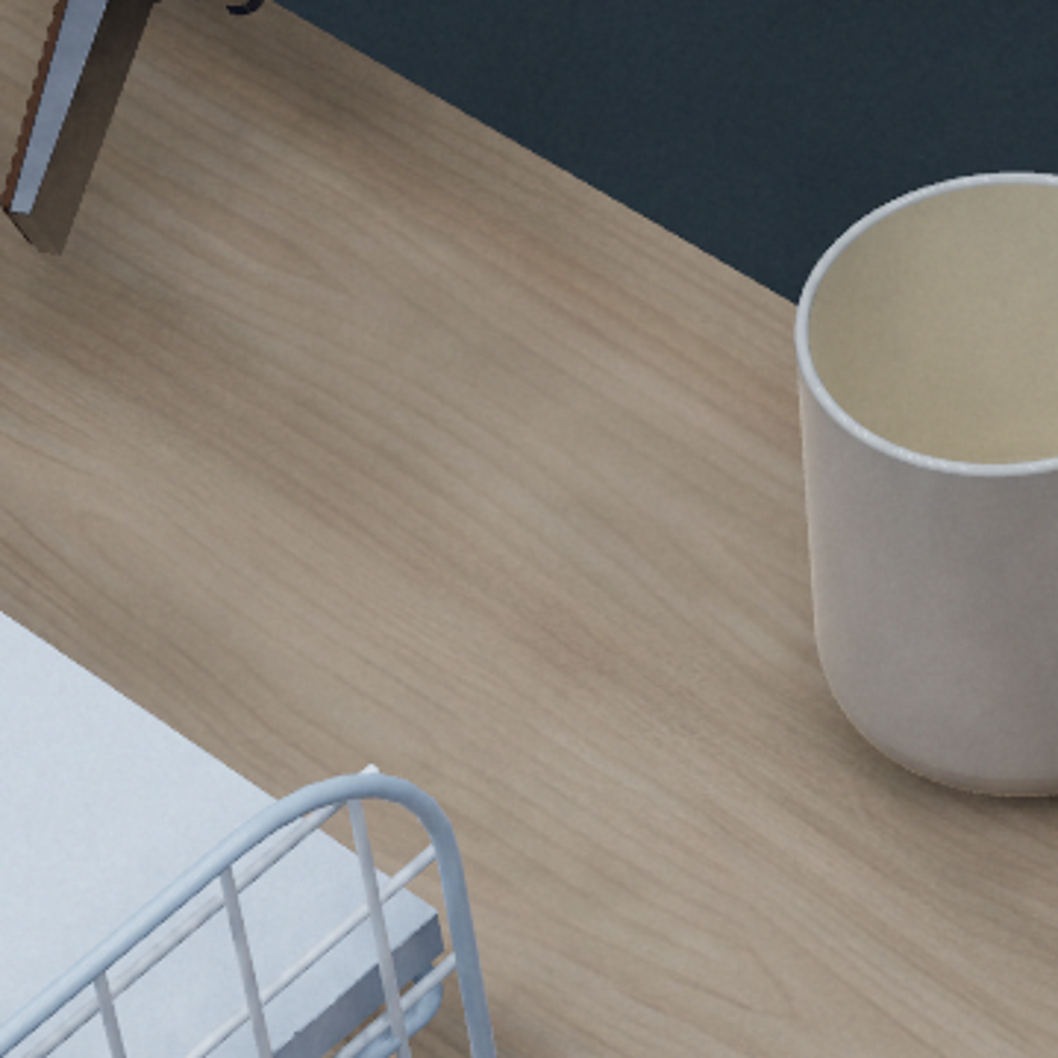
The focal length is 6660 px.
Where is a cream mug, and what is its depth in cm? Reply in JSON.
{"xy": [968, 324], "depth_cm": 127.8}
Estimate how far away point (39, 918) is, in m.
0.998
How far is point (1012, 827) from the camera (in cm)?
126.5
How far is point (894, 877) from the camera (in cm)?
125.8
